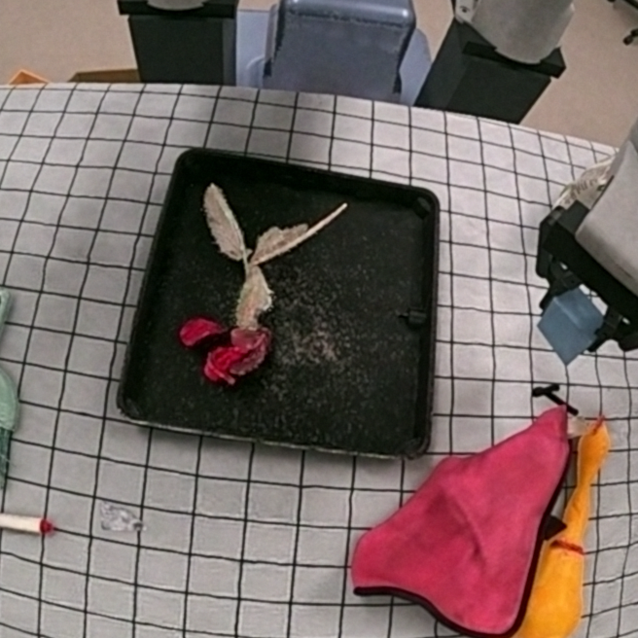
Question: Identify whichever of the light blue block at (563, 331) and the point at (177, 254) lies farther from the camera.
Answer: the point at (177, 254)

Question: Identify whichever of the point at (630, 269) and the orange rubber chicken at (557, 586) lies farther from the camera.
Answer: the orange rubber chicken at (557, 586)

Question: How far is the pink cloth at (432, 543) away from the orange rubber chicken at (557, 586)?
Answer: about 13.6cm

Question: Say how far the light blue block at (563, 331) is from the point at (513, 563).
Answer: about 23.1cm

